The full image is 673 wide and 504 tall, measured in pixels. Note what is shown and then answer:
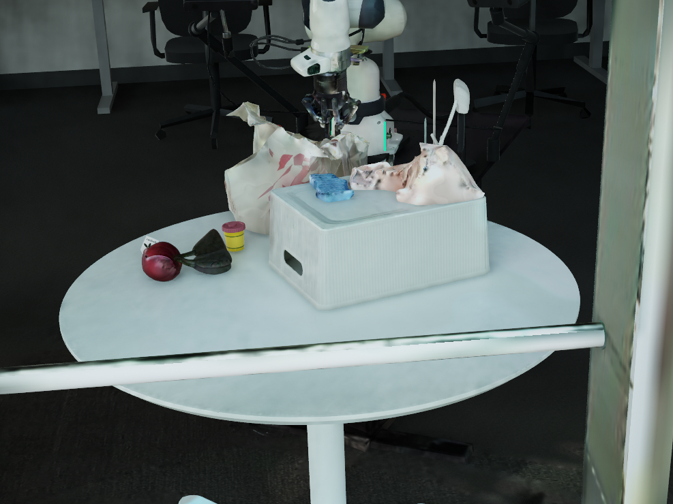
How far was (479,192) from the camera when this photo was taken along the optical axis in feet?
7.126

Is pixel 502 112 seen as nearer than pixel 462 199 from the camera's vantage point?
No

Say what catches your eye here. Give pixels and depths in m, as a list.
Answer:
- crumpled cloth [429, 183]: 2.158 m
- white plastic bin [352, 270]: 2.093 m
- blue kitchen sponge [326, 191]: 2.206 m

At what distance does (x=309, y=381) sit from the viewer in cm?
184.5

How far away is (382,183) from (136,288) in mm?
536

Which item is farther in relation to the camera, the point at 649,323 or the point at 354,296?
the point at 354,296

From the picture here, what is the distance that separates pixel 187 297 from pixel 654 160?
1075mm

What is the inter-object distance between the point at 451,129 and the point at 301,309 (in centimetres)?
120.5

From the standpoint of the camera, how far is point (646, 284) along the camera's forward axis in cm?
142.5

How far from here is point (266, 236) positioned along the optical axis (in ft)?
8.079

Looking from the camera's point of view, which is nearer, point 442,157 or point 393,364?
point 393,364

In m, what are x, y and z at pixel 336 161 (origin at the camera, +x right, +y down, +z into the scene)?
(0.000, -0.203, 2.513)

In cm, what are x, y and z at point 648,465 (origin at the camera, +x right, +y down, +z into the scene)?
(42.7, 29.3, 153.1)

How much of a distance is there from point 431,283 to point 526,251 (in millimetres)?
271

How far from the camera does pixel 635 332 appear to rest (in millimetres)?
1458

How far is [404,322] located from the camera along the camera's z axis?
2.041 meters

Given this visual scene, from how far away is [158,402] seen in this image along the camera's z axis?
180.8 centimetres

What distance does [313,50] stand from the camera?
2.423 meters
